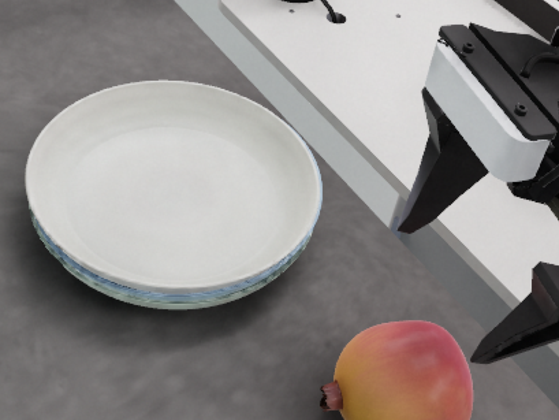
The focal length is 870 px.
- Pixel (112, 319) or pixel (371, 107), which one's closer?
= pixel (112, 319)
- Between the pomegranate at pixel (420, 370) and the white plate at pixel (115, 190), which is at greater depth?
= white plate
- How far is the pomegranate at pixel (420, 370) away from pixel (241, 38) in cm? Just the number.
= 167.9
- What distance is there between pixel (47, 101) and pixel (115, 177) in cm? Just the number.
= 12.2
- distance from the white plate at pixel (115, 190) to the green plate at pixel (200, 303) in cm? Just the number.
= 11.6
